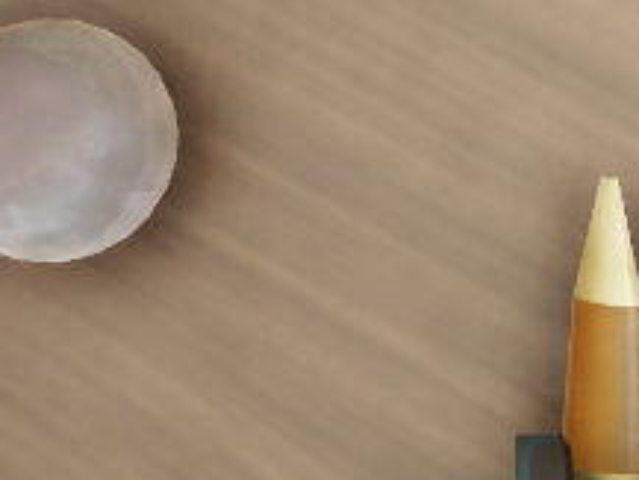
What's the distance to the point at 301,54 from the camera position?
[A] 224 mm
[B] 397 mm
A
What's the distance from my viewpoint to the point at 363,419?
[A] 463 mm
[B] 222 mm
B
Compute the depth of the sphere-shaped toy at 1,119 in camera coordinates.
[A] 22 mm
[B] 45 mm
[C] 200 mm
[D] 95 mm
C
